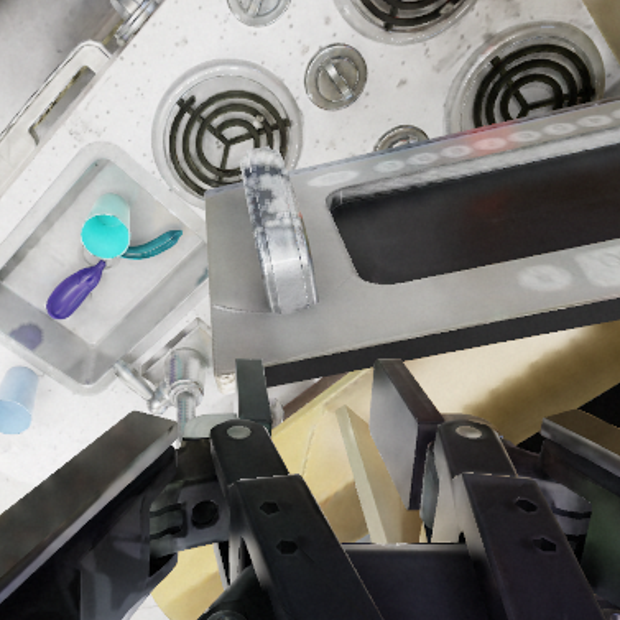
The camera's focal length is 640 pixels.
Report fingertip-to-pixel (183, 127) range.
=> 44.6 cm
